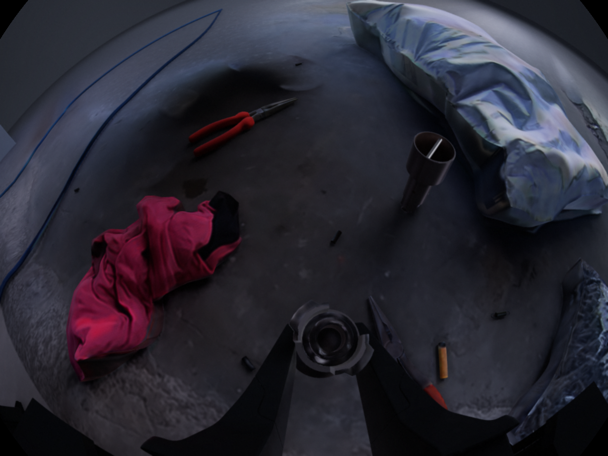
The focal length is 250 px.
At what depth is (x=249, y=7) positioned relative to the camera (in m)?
1.05

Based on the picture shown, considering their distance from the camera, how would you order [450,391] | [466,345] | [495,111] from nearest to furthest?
[450,391], [466,345], [495,111]

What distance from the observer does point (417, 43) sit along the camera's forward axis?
32.1cm

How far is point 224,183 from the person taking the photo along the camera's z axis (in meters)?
0.32

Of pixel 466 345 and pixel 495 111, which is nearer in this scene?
pixel 466 345

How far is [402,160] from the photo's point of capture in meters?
0.31

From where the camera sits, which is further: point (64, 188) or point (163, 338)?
point (64, 188)

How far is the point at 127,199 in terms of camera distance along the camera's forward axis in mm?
335

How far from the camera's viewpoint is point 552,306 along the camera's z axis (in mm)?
185

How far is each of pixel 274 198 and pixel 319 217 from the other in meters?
0.06

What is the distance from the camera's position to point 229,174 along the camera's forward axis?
328 mm

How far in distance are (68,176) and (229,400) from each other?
63.7 cm

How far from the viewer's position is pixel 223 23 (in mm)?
868

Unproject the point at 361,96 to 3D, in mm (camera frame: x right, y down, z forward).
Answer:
(106, -241, 399)

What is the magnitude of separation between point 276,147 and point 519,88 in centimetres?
37.0

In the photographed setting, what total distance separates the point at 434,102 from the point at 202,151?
38.8 cm

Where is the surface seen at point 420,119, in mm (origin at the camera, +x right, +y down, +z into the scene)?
(196, -182, 356)
